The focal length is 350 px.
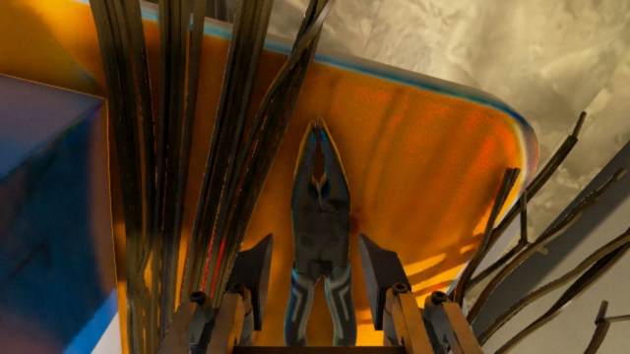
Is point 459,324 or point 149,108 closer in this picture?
point 459,324

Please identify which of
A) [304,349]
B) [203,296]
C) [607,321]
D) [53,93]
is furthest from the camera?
[607,321]

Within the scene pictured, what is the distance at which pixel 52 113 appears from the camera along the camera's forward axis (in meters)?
0.14

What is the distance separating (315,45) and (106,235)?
0.15 metres

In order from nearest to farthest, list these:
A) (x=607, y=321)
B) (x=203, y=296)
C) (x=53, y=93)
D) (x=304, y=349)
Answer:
1. (x=304, y=349)
2. (x=203, y=296)
3. (x=53, y=93)
4. (x=607, y=321)

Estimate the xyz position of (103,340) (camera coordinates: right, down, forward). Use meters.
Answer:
(-0.140, 0.109, 0.234)

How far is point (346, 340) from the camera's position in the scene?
23.7cm

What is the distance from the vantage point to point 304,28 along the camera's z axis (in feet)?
0.43

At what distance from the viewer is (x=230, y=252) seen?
205 millimetres

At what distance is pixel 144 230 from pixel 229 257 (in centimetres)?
5.0

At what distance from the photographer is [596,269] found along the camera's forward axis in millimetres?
173

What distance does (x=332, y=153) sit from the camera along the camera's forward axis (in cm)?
16.3

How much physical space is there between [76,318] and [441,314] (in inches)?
7.43

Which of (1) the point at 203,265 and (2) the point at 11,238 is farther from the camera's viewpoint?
(1) the point at 203,265

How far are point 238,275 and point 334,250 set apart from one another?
0.230 ft

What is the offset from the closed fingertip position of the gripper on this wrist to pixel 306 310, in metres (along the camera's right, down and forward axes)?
(-0.006, 0.051, 0.029)

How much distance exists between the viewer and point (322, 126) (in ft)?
0.51

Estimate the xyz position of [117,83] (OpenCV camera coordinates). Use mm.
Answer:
(-81, -39, 145)

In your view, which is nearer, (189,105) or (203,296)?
(203,296)

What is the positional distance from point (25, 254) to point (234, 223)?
0.291 ft

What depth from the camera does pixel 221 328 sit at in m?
0.10

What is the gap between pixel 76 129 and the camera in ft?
0.45

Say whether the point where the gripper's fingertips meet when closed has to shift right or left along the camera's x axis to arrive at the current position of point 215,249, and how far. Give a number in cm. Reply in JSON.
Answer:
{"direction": "left", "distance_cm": 5.9}

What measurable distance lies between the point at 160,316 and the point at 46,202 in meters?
0.14

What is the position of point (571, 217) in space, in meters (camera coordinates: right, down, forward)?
(0.135, 0.022, 0.187)

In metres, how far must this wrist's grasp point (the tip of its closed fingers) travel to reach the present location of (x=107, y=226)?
0.12

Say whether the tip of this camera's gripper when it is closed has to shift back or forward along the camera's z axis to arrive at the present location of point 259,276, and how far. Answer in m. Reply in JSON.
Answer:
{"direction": "back", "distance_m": 0.054}
